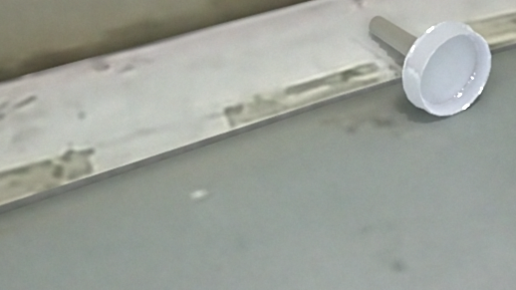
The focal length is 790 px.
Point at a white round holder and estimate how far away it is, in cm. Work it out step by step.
Position in the image: (434, 65)
Opposite edges: (425, 110), (431, 27)
Apparent size = √((431 - 425)² + (110 - 27)²) = 83 px
Actual size ≈ 4.7 cm
Depth = focal length · actual size / apparent size = 790 · 4.7 / 83 = 44.7 cm
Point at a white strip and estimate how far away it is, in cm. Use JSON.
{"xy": [147, 103], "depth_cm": 46.3}
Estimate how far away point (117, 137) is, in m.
0.444
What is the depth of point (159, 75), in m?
0.481
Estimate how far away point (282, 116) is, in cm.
45.9
